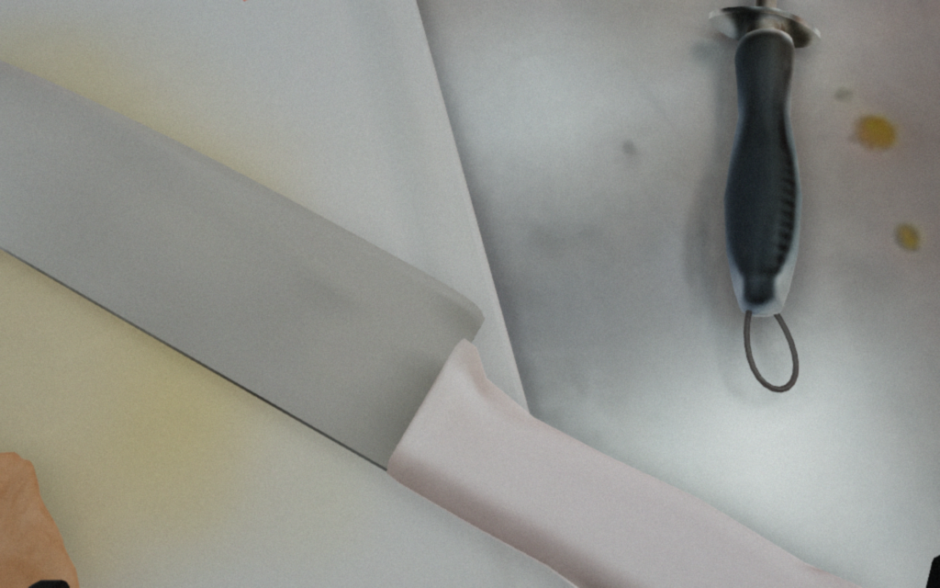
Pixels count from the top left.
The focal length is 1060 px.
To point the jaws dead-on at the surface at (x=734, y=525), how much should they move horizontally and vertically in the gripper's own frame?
right by 6.2 centimeters, down by 8.7 centimeters
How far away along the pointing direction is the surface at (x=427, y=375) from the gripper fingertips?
14.5 centimeters
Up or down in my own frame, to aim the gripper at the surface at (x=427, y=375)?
down
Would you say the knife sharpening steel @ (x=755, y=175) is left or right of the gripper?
right
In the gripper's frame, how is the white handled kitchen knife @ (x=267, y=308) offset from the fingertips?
left by 5.3 centimeters, down by 4.6 centimeters, forward by 15.4 centimeters
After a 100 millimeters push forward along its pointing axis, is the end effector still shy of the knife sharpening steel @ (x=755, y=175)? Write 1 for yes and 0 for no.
1
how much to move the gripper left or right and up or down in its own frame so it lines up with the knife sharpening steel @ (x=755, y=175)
right by 8.0 centimeters, down by 2.8 centimeters
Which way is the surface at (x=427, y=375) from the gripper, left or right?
left
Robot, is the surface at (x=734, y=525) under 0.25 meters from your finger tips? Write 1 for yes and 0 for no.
1
